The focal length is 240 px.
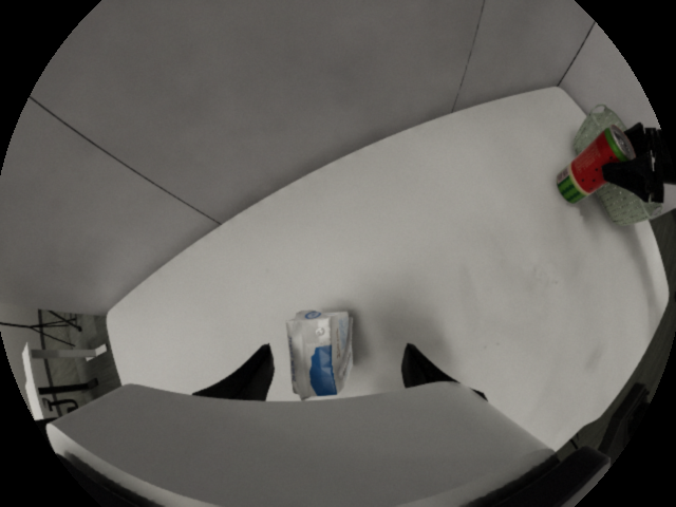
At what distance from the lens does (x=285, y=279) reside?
0.948ft

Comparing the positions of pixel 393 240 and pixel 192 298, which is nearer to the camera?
pixel 393 240

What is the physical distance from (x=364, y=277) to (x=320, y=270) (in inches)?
2.10

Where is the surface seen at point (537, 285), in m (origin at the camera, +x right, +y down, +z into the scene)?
(0.262, 0.042, 0.236)

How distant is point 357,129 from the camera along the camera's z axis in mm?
274

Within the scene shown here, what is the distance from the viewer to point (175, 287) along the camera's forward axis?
12.36 inches

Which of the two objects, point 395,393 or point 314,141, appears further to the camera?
point 314,141

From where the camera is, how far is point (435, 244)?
10.64 inches

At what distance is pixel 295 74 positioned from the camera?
0.167 m

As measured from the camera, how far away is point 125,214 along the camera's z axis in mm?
197

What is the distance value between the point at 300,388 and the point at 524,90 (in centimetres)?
60.6

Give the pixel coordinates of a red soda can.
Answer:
(571, 189)

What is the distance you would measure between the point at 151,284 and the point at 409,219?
42.4 centimetres

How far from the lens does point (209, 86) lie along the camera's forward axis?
13.9cm

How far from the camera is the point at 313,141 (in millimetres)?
262

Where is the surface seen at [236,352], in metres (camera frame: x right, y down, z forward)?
(-0.135, 0.131, 0.278)

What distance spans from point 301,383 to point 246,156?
0.229 m

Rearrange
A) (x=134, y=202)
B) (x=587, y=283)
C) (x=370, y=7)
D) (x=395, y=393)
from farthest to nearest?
(x=587, y=283)
(x=134, y=202)
(x=370, y=7)
(x=395, y=393)
